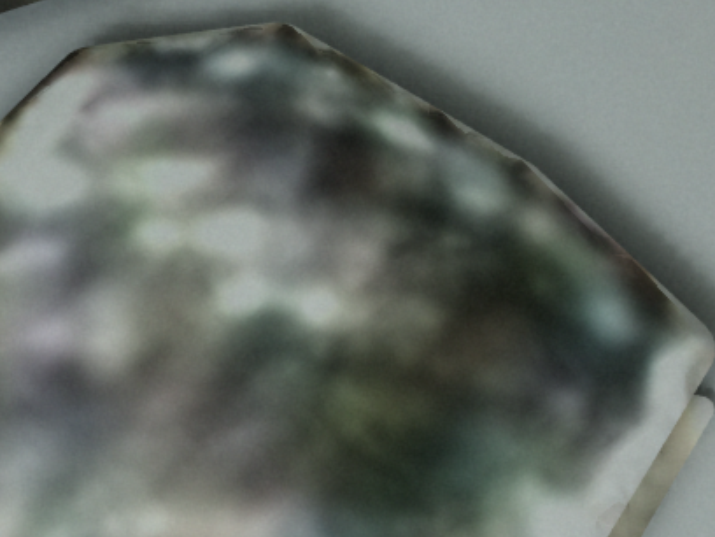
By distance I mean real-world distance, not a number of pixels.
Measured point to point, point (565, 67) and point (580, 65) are 2 millimeters apart.
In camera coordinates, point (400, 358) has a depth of 302 millimeters.
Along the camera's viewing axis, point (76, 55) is 320 millimeters out.
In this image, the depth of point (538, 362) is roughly 303 millimeters.
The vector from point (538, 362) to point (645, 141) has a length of 35 millimeters.
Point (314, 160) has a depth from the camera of 312 millimeters.
